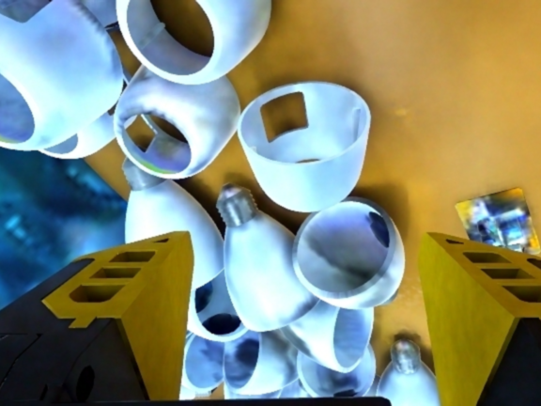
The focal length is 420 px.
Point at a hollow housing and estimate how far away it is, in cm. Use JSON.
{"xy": [316, 189], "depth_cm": 20.4}
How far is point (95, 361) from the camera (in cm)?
7.5
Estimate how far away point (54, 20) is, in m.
0.166
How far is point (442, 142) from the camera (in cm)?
24.2
